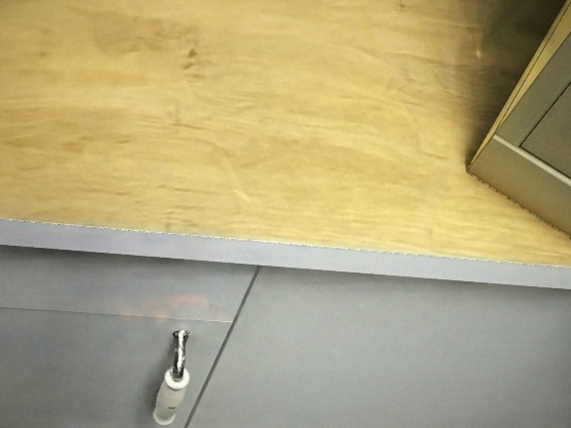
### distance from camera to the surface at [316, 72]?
53.5 centimeters

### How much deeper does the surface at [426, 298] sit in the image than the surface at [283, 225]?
11.7 centimeters

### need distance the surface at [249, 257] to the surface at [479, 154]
15.3 centimeters

